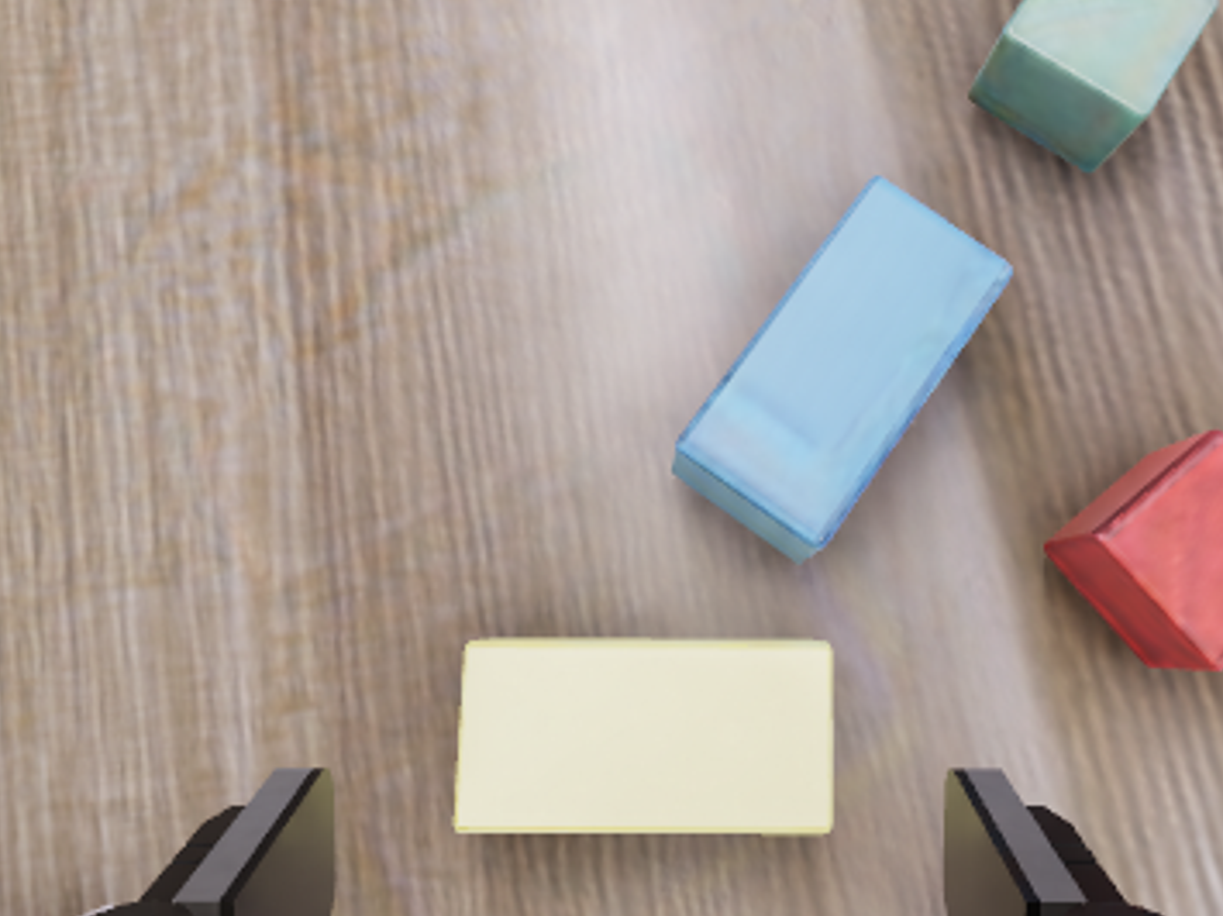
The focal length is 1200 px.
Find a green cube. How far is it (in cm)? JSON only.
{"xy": [1083, 67], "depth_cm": 21.7}
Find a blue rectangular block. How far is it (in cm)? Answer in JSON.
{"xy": [814, 456], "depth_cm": 20.0}
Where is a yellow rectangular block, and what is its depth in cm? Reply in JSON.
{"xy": [587, 714], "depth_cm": 19.2}
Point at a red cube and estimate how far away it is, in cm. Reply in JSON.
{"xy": [1221, 576], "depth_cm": 19.6}
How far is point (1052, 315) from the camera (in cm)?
23.7
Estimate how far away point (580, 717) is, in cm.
19.2
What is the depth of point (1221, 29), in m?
0.251
